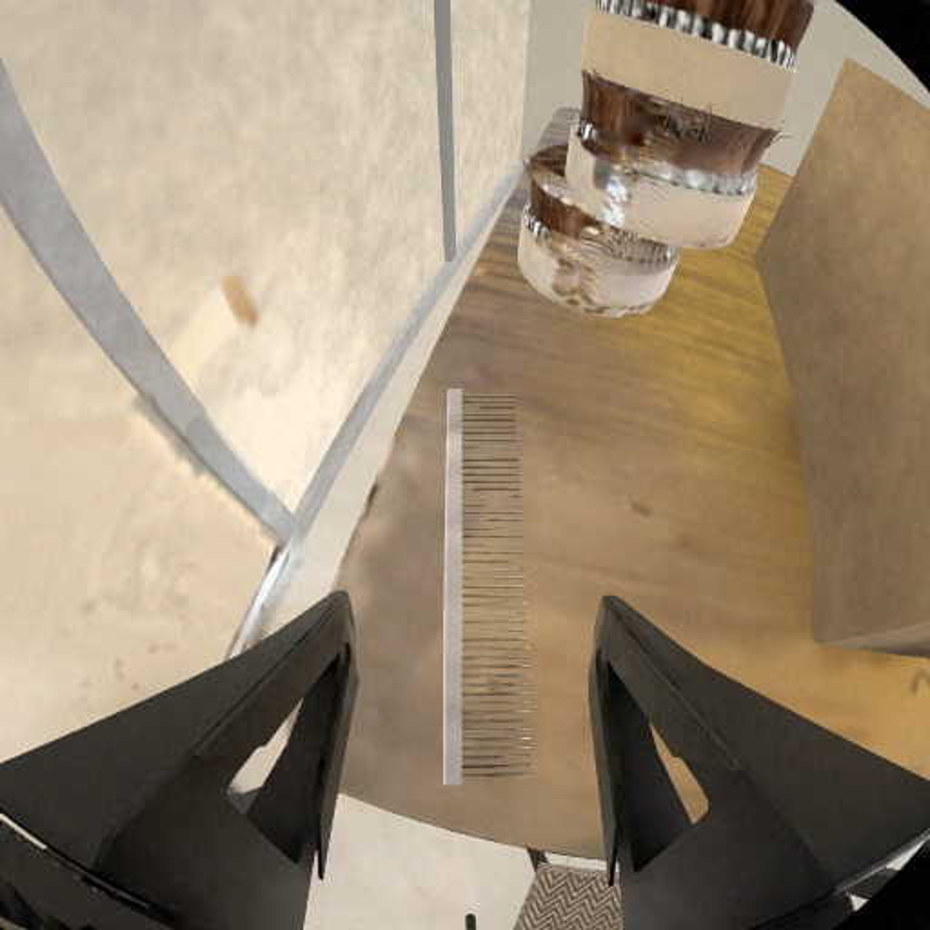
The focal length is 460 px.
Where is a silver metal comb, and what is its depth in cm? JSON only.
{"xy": [451, 747], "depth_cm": 12.5}
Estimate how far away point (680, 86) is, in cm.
10.4
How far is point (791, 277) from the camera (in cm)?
20.4
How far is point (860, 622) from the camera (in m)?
0.115
